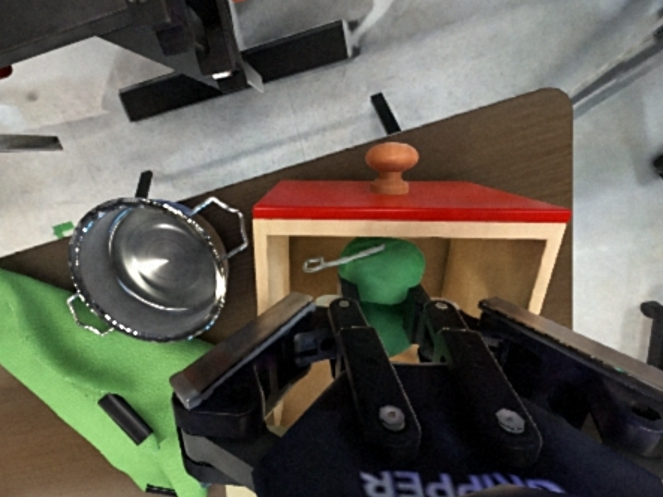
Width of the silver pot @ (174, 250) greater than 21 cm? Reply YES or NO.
NO
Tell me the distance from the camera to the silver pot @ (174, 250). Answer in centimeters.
roughly 22.3 cm
